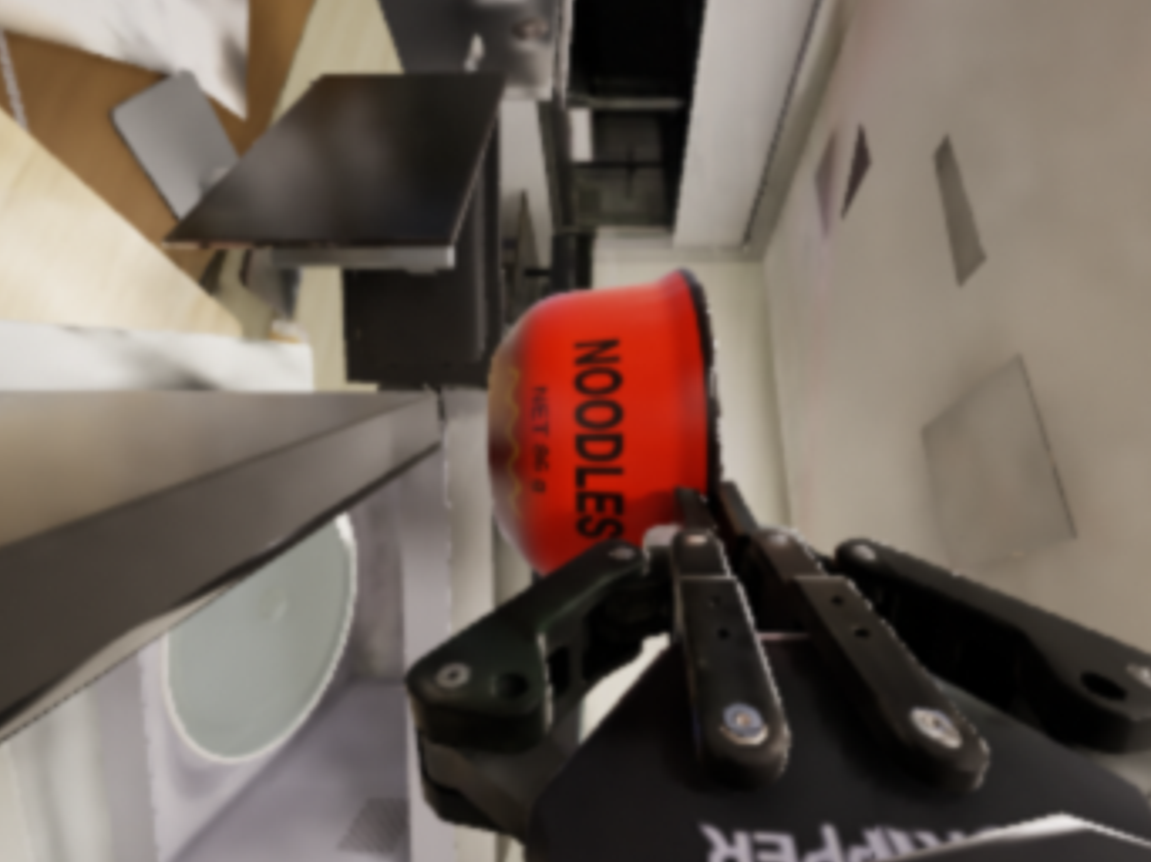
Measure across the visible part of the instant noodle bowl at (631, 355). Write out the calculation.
True span ≈ 8.0 cm
Opposite edges: (488, 448), (719, 397)
Apparent span = √((719 - 488)² + (448 - 397)²) = 237 px
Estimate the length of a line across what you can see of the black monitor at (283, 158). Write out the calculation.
True span ≈ 51.2 cm
Opposite edges: (134, 158), (481, 158)
Apparent span = 481 - 134 = 347 px
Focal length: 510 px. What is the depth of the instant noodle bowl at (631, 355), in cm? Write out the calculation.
Depth = focal length · true span / apparent span = 510 · 8.0 / 237 = 17.2 cm
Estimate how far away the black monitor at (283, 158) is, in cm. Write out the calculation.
Depth = focal length · true span / apparent span = 510 · 51.2 / 347 = 75.3 cm
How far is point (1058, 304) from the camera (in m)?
1.536
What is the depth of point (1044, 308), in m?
1.584
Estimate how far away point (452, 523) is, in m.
0.319
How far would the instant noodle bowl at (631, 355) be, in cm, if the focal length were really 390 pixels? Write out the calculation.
Depth = focal length · true span / apparent span = 390 · 8.0 / 237 = 13.2 cm
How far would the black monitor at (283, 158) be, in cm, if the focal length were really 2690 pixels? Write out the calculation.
Depth = focal length · true span / apparent span = 2690 · 51.2 / 347 = 396.9 cm
